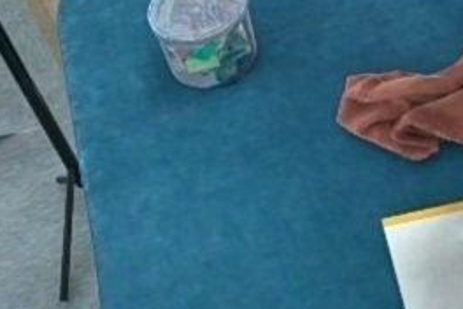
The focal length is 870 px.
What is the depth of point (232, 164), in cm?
83.6
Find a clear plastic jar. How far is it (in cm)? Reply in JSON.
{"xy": [185, 65], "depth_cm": 87.9}
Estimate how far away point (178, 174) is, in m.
0.84
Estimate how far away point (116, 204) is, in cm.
83.8
